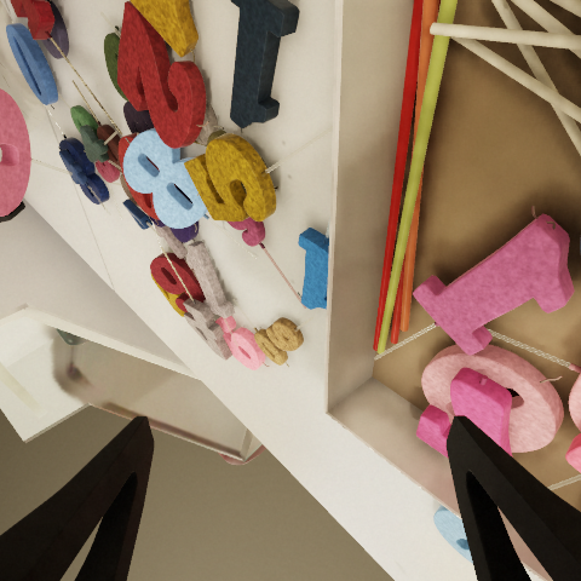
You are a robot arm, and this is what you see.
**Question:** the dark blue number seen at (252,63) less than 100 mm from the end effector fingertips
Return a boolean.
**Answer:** False

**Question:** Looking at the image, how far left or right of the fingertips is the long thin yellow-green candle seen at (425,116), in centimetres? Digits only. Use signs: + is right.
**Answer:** 4.5

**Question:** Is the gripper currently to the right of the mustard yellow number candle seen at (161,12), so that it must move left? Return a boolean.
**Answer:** True

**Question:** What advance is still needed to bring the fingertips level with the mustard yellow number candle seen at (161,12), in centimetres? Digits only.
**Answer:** 19.3

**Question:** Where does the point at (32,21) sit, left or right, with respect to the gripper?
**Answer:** left

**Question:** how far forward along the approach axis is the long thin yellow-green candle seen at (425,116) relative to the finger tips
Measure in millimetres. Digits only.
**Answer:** 77

